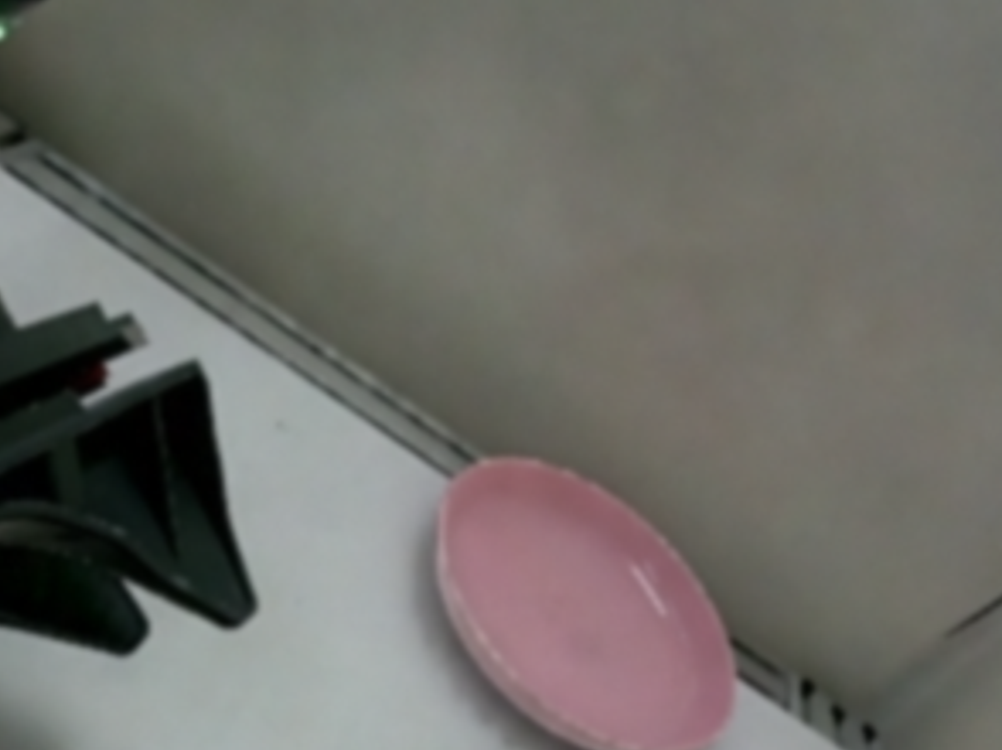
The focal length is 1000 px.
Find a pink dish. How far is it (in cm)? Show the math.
Position in the image: (584, 635)
Opposite edges: (450, 482), (712, 744)
Span in pixels = √((712 - 450)² + (744 - 482)²) = 371 px
Real span ≈ 19.8 cm
Distance from the camera = focal length × real span / span in pixels = 1000 × 19.8 / 371 = 53.4 cm
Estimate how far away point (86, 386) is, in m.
0.283
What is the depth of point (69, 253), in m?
0.516
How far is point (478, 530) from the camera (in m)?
0.561
